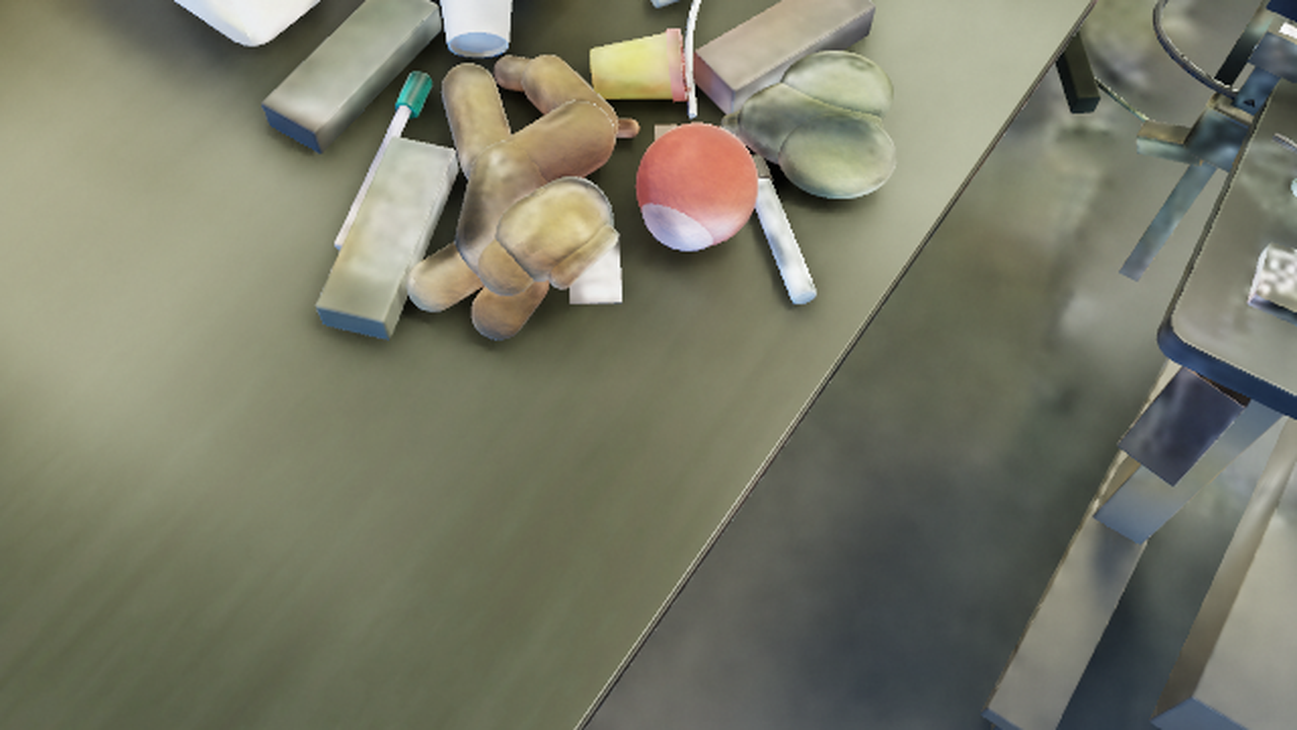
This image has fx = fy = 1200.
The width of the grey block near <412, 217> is 1.8 inches.
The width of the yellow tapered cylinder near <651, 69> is 1.4 inches.
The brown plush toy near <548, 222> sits 26.3 inches from the camera.
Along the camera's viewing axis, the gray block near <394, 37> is 31.2 inches out.
